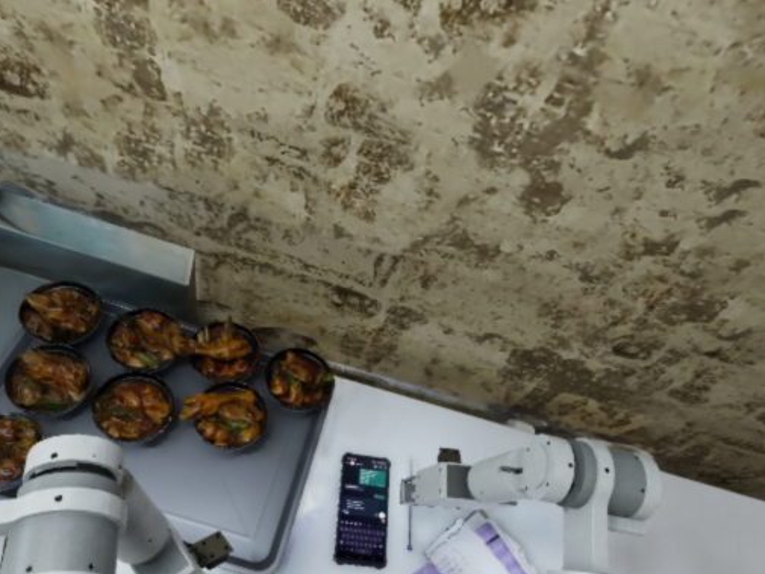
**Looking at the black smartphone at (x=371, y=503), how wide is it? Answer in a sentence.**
To fit around the black smartphone at (x=371, y=503), the fingers should spread 7.5 cm.

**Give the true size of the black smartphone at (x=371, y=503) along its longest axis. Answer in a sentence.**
Measured end to end, the black smartphone at (x=371, y=503) is approximately 16.0 cm.

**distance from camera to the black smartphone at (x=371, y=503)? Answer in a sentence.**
The black smartphone at (x=371, y=503) sits 82.5 cm from the camera.

